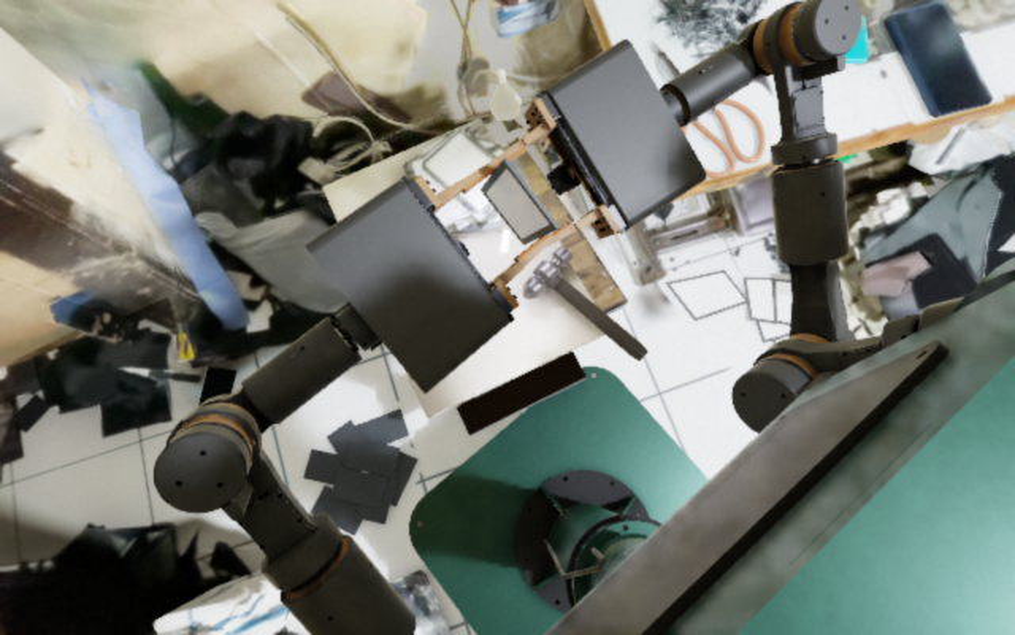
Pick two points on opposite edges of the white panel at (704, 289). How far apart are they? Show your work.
Physical size ≈ 10.3 cm
Edges: (700, 274), (713, 314)
Size in the image = √((713 - 700)² + (314 - 274)²) = 42 px
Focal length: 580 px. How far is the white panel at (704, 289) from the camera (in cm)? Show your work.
Distance = focal length × physical size / size in the image = 580 × 10.3 / 42 = 142.2 cm
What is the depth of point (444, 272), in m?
0.44
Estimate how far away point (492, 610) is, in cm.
102.3
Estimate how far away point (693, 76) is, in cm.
51.7
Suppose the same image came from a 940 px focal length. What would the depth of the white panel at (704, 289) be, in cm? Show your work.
Distance = focal length × physical size / size in the image = 940 × 10.3 / 42 = 230.5 cm
